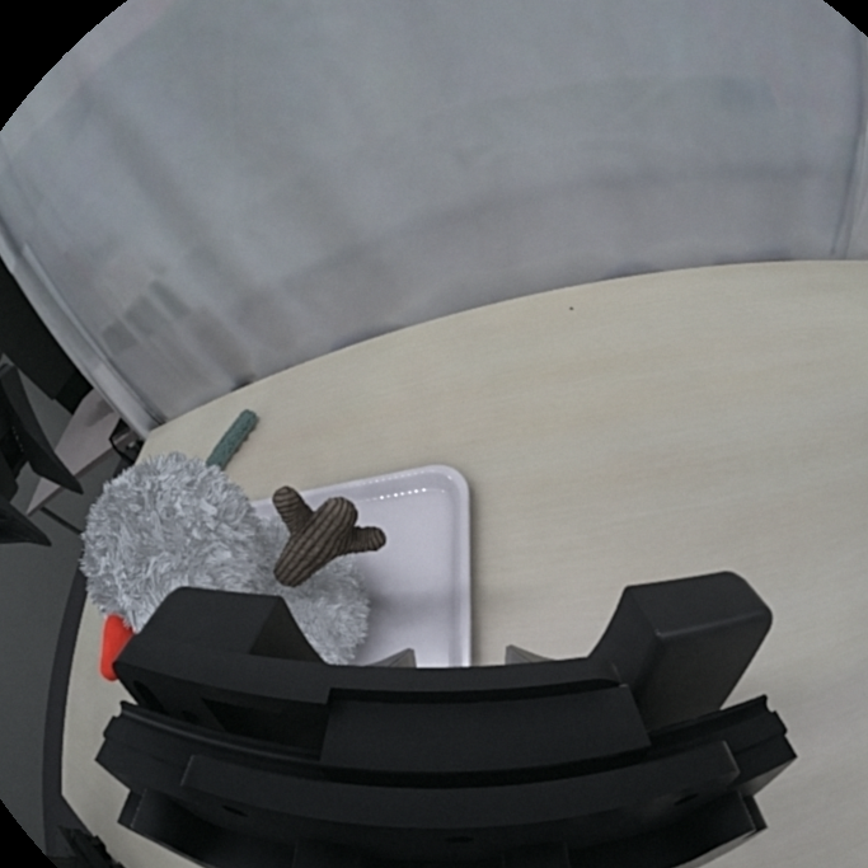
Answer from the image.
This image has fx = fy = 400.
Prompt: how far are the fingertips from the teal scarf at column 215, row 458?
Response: 16.5 inches

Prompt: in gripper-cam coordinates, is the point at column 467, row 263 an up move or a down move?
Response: Up

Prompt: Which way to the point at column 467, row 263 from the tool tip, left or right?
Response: Right

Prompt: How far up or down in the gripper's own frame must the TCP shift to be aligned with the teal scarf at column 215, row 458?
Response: 1.2 inches down

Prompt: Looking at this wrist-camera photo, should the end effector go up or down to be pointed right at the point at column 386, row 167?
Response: Up

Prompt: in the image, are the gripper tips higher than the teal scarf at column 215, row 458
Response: No

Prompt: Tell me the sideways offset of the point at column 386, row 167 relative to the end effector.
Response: 2.7 inches left

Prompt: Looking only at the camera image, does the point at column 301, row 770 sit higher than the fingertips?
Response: No

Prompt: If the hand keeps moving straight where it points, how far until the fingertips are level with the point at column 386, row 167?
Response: 12.4 inches

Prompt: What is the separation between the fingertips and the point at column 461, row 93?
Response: 16.7 inches

